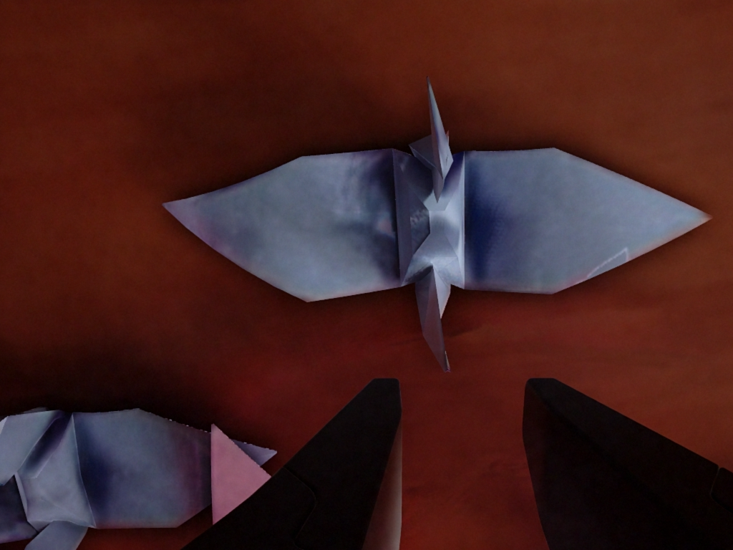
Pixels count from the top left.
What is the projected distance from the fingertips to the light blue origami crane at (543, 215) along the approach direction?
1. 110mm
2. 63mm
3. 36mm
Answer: 2
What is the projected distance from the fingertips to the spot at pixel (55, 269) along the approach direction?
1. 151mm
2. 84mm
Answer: 2
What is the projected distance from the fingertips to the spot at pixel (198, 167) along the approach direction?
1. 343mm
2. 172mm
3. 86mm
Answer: 3
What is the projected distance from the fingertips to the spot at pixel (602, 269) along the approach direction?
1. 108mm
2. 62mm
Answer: 2
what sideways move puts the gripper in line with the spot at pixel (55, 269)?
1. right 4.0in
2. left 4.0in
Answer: 2
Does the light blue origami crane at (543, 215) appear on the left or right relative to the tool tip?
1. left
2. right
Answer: 2
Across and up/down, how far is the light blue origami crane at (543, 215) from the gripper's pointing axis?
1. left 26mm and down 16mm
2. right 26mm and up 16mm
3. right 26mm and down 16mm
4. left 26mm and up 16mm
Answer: 2
